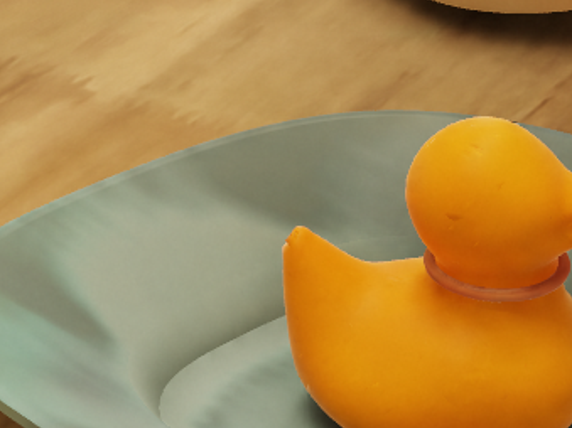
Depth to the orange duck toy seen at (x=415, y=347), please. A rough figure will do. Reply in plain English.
I'd estimate 33 cm.

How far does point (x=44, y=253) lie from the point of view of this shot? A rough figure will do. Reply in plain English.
Approximately 36 cm.

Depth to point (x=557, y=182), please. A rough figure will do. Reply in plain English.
I'd estimate 32 cm.

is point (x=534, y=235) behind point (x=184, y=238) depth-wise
No.

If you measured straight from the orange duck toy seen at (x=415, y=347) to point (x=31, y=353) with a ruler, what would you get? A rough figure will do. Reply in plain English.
Somewhere around 6 cm.

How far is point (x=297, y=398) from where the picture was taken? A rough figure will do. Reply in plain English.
The depth is 35 cm.

